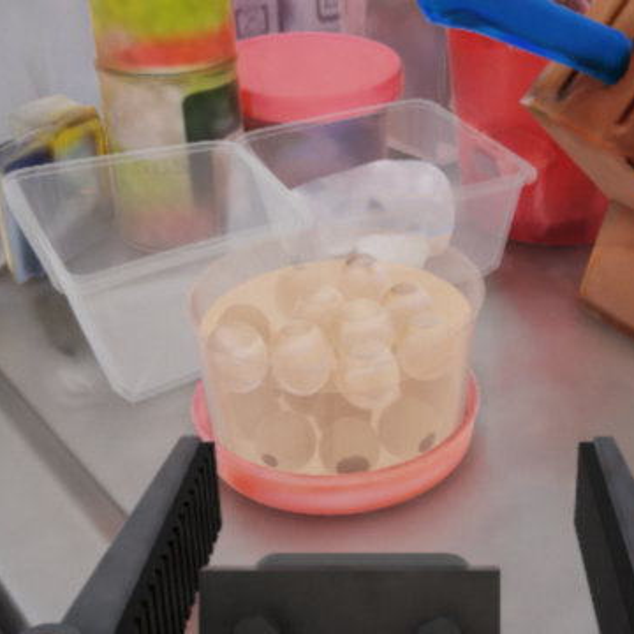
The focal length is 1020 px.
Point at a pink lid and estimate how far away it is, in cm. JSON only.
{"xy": [361, 497], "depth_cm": 42.8}
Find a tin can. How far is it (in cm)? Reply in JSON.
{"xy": [208, 104], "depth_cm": 59.9}
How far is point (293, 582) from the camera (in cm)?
9.1
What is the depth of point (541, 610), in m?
0.388
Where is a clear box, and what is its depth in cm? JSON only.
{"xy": [159, 224], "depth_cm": 60.0}
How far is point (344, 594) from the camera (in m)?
0.091
